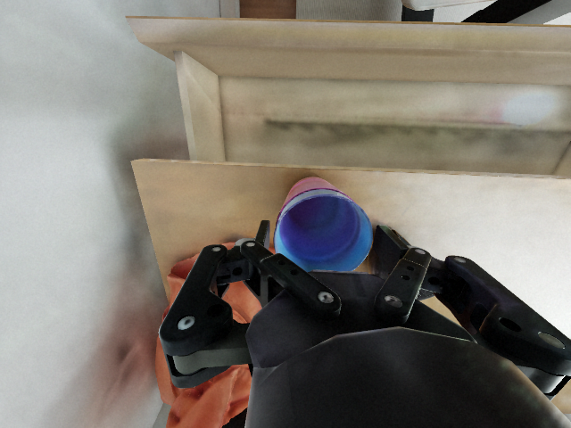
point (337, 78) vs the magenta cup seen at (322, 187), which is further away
point (337, 78)
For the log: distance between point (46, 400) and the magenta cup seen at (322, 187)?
0.352 metres
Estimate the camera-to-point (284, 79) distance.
0.390 metres
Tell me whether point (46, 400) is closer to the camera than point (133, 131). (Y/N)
Y
